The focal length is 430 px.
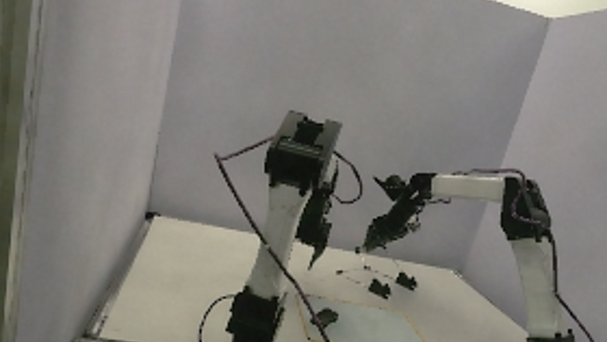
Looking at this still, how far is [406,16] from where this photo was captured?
1.46m

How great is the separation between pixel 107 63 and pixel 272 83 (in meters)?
0.84

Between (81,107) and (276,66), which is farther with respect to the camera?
(276,66)

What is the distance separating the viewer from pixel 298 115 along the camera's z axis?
0.72 m

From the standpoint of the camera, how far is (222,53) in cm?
137.1

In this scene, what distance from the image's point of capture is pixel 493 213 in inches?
63.78

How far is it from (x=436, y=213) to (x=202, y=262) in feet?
3.02

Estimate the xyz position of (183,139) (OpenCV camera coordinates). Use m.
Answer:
(-0.408, -0.103, 1.402)

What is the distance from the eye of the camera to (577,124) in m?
1.36

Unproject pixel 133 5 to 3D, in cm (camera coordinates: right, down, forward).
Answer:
(-28.7, -27.4, 70.9)

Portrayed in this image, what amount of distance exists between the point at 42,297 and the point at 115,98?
0.34 metres

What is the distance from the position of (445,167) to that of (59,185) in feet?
4.47

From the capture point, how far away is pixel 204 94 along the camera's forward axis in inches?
54.57

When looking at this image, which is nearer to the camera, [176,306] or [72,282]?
[72,282]

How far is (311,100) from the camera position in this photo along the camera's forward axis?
1.46 metres

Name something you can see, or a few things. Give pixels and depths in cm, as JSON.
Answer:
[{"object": "whiteboard", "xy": [397, 327], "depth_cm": 104.3}]

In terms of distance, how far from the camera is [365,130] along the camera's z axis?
1512 mm

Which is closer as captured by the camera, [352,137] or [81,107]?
[81,107]
